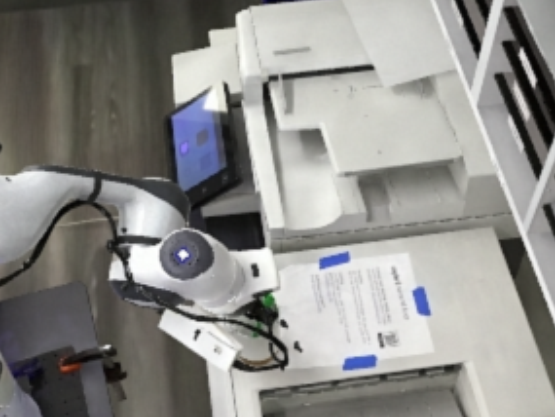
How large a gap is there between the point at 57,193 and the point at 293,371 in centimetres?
61.1

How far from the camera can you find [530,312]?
2168mm

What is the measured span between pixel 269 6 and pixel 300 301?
66.7cm

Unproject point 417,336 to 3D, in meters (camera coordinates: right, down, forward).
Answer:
(0.248, 0.227, 1.621)

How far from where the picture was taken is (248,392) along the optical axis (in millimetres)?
1558

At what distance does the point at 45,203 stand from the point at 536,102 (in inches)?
26.19

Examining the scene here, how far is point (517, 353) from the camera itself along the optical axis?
62.98 inches

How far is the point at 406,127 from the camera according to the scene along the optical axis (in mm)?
1750

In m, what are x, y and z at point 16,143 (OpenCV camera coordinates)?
(-0.951, -0.238, 3.240)

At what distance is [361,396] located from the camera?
5.455ft

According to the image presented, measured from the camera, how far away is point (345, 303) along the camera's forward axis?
1664mm

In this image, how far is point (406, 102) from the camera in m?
1.805

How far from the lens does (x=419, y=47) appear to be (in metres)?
1.858

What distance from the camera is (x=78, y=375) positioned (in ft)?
5.605

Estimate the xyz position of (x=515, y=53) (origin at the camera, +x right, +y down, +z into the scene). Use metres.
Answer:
(0.335, -0.219, 1.288)
